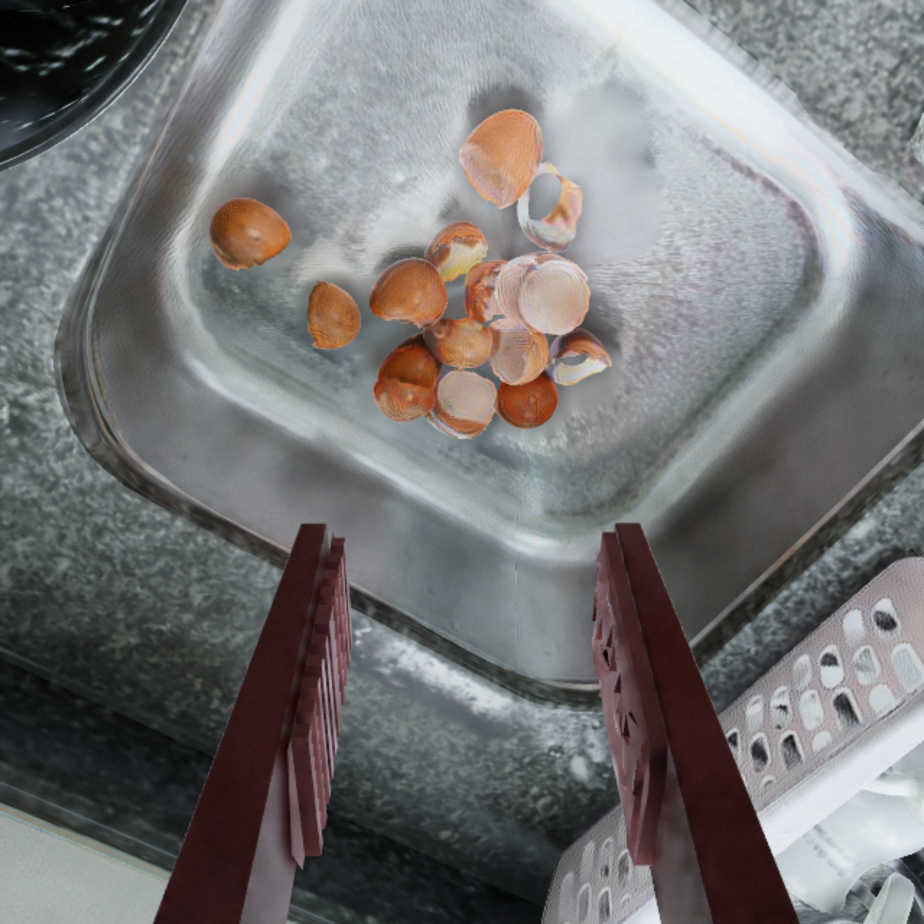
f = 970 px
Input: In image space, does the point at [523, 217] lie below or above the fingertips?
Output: Above.
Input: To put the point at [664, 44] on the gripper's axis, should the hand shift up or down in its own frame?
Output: up
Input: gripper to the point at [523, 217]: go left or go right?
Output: right
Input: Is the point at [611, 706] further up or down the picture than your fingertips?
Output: Down.
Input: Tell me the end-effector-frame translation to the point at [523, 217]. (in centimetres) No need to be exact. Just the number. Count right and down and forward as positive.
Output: [3, 6, 43]
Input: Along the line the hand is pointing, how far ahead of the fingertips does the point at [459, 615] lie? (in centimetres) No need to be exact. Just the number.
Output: 34
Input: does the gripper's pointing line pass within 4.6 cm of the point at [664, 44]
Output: No.
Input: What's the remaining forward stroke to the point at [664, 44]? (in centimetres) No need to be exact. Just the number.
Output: 37
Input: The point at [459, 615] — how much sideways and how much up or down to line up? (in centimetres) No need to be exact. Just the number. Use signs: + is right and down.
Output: [0, 28]
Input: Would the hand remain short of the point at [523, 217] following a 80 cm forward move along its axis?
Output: No.
